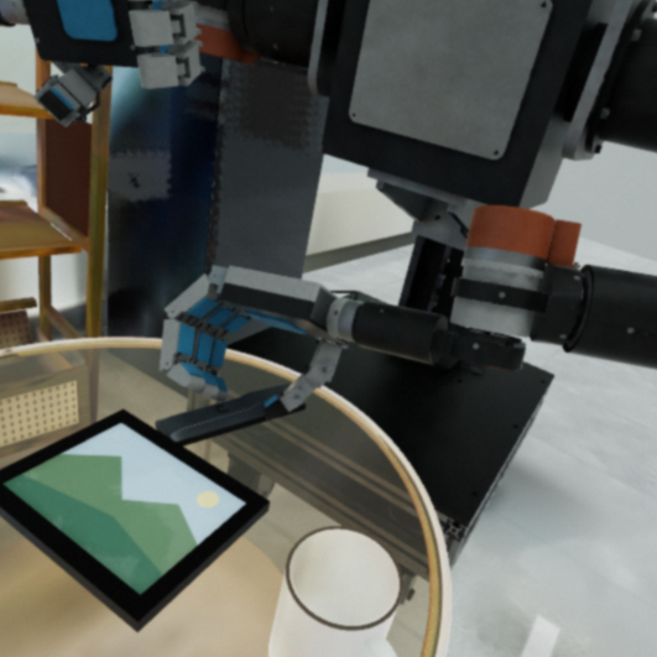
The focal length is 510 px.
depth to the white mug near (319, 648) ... 310 millimeters
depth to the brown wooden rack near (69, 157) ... 1006 millimeters
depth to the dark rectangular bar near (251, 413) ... 601 millimeters
